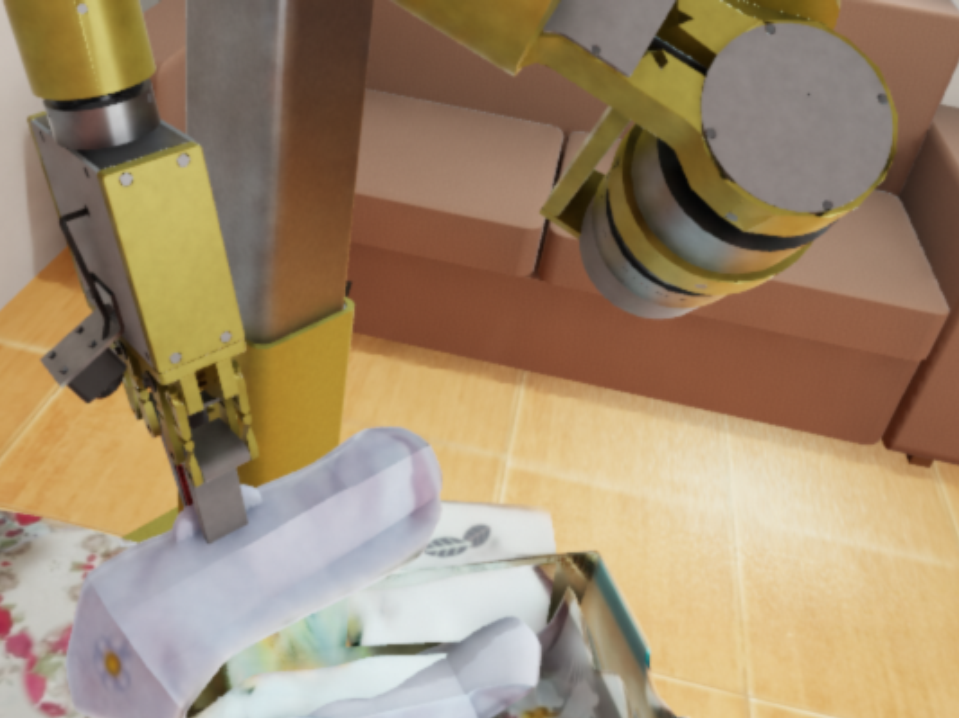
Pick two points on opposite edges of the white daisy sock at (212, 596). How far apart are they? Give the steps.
Actual size ≈ 22.7 cm
Opposite edges: (73, 707), (417, 435)
Apparent size = √((417 - 73)² + (707 - 435)²) = 439 px
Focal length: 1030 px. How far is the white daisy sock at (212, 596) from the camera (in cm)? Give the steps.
Distance = focal length × actual size / apparent size = 1030 × 22.7 / 439 = 53.3 cm
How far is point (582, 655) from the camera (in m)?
0.74
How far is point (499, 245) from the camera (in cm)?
219.2
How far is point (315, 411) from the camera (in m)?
1.12
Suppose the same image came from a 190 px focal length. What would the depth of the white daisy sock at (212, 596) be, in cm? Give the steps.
Distance = focal length × actual size / apparent size = 190 × 22.7 / 439 = 9.8 cm
